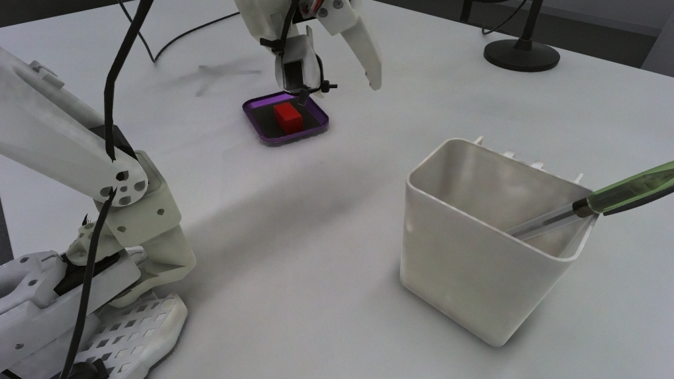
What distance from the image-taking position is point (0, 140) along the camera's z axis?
129mm

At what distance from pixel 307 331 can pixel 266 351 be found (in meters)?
0.029

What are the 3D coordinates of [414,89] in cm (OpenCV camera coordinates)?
(10.9, -13.9, 48.8)

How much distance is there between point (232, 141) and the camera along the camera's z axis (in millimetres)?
409

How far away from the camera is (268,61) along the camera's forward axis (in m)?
0.577

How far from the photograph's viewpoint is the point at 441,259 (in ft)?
0.688

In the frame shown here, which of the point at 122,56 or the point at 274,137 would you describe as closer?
the point at 122,56

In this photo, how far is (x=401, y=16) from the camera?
0.727 meters

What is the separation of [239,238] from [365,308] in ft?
0.404

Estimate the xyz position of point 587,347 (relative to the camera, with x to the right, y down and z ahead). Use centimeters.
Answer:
(16.0, 10.1, 22.4)

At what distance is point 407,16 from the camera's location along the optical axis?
0.726 m

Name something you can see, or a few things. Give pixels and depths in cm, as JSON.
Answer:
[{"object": "white container", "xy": [488, 201], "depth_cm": 23.4}, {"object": "red block", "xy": [294, 126], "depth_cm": 40.5}]

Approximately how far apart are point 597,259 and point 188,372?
0.306 meters

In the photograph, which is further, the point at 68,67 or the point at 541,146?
the point at 68,67

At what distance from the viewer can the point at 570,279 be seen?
0.854 ft

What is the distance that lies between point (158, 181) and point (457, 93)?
40.3cm

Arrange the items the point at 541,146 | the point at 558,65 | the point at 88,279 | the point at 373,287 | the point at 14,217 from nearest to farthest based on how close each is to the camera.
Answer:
the point at 88,279
the point at 373,287
the point at 14,217
the point at 541,146
the point at 558,65

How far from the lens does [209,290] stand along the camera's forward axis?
26.3cm
